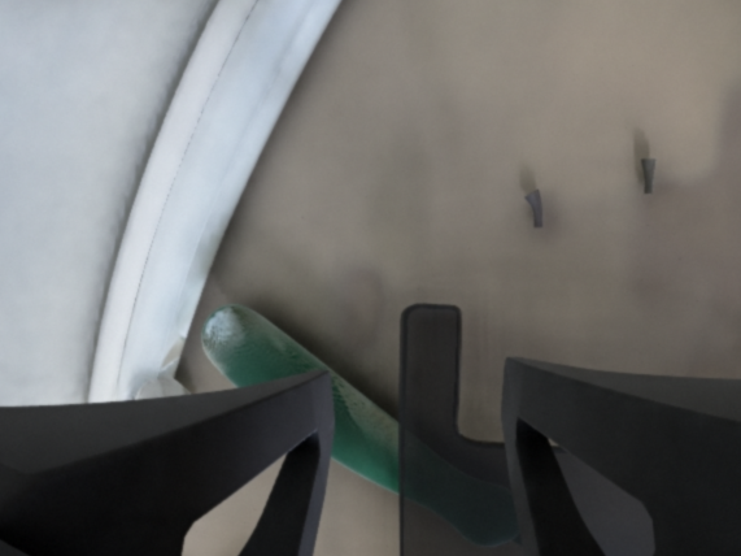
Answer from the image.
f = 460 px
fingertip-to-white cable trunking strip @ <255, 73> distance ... 9.2 centimetres
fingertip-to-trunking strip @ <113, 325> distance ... 11.7 centimetres
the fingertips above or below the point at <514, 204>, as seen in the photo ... below
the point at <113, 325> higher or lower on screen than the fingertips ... higher
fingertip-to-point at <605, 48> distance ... 10.0 centimetres
